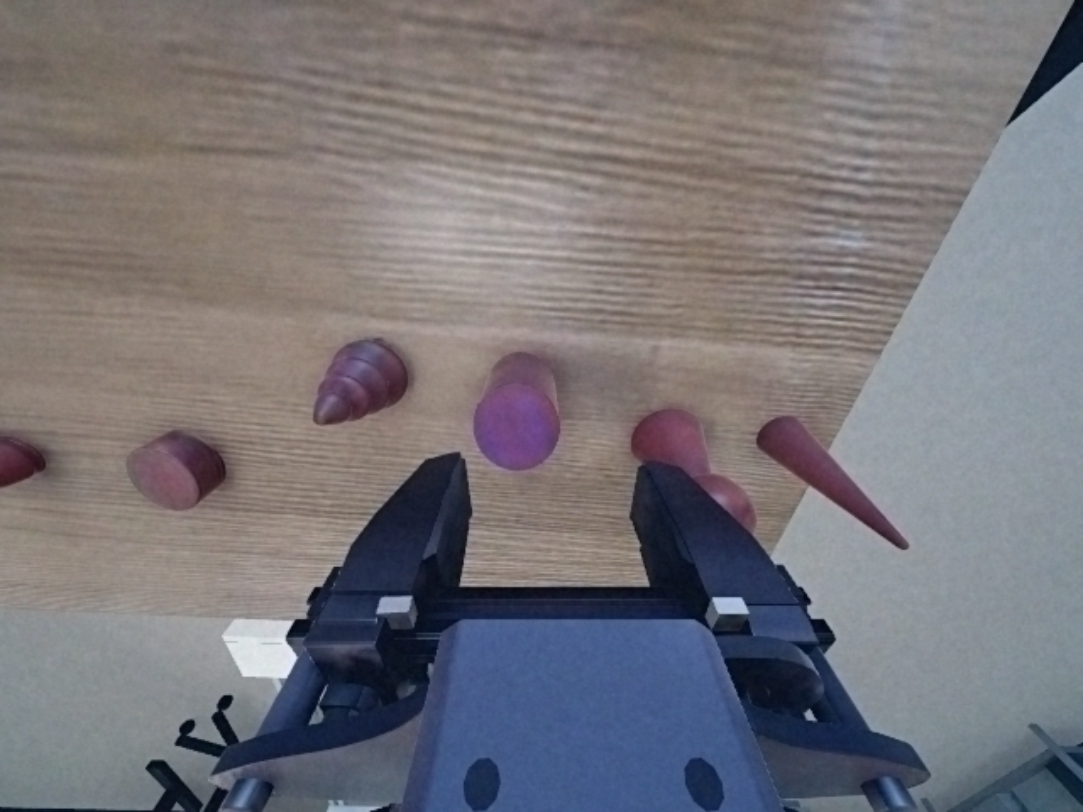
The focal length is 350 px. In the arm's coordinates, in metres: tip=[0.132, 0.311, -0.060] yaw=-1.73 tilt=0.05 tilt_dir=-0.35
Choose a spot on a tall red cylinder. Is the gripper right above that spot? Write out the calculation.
Tall red cylinder: at (527, 442)
Going straight down, the gripper lands at: (548, 422)
Error right in the picture ≈ -0.009 m
Error up in the picture ≈ -0.009 m
Picture right, in the arm's axes = (cos(yaw), sin(yaw)) = (cos(-1.73), sin(-1.73)) = (-0.159, -0.987)
Picture up, in the arm's axes = (-sin(yaw), cos(yaw)) = (0.987, -0.159)
Move = error right · picture right + error up · picture up = -0.009 · (-0.159, -0.987) + (-0.009) · (0.987, -0.159) = (-0.007, 0.010) m
New position = tip + move = (0.132, 0.311) + (-0.007, 0.010) = (0.125, 0.321) m
Distance to move = √((-0.007)² + 0.010²) = 0.012 m
Lined up (within 0.02 m)? 0.012 < 0.02, so yes
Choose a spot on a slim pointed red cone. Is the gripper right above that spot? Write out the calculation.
Slim pointed red cone: at (779, 433)
Going straight down, the gripper lands at: (548, 422)
Error right in the picture ≈ 0.120 m
Error up in the picture ≈ -0.024 m
Picture right, in the arm's axes = (cos(yaw), sin(yaw)) = (cos(-1.73), sin(-1.73)) = (-0.159, -0.987)
Picture up, in the arm's axes = (-sin(yaw), cos(yaw)) = (0.987, -0.159)
Move = error right · picture right + error up · picture up = 0.120 · (-0.159, -0.987) + (-0.024) · (0.987, -0.159) = (-0.043, -0.115) m
New position = tip + move = (0.132, 0.311) + (-0.043, -0.115) = (0.089, 0.196) m
Distance to move = √((-0.043)² + (-0.115)²) = 0.123 m
Lined up (within 0.02 m)? 0.123 ≥ 0.02, so no
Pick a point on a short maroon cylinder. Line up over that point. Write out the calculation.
Short maroon cylinder: at (188, 479)
Going straight down, the gripper lands at: (548, 422)
Error right in the picture ≈ -0.184 m
Error up in the picture ≈ -0.045 m
Picture right, in the arm's axes = (cos(yaw), sin(yaw)) = (cos(-1.73), sin(-1.73)) = (-0.159, -0.987)
Picture up, in the arm's axes = (-sin(yaw), cos(yaw)) = (0.987, -0.159)
Move = error right · picture right + error up · picture up = -0.184 · (-0.159, -0.987) + (-0.045) · (0.987, -0.159) = (-0.015, 0.189) m
New position = tip + move = (0.132, 0.311) + (-0.015, 0.189) = (0.117, 0.500) m
Distance to move = √((-0.015)² + 0.189²) = 0.190 m
Lined up before the move (within 0.02 m)? 0.190 ≥ 0.02, so no
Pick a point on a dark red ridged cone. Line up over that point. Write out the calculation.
Dark red ridged cone: at (369, 379)
Going straight down, the gripper lands at: (548, 422)
Error right in the picture ≈ -0.075 m
Error up in the picture ≈ 0.013 m
Picture right, in the arm's axes = (cos(yaw), sin(yaw)) = (cos(-1.73), sin(-1.73)) = (-0.159, -0.987)
Picture up, in the arm's axes = (-sin(yaw), cos(yaw)) = (0.987, -0.159)
Move = error right · picture right + error up · picture up = -0.075 · (-0.159, -0.987) + 0.013 · (0.987, -0.159) = (0.025, 0.072) m
New position = tip + move = (0.132, 0.311) + (0.025, 0.072) = (0.157, 0.383) m
Distance to move = √(0.025² + 0.072²) = 0.076 m
Lined up before the move (within 0.02 m)? 0.076 ≥ 0.02, so no
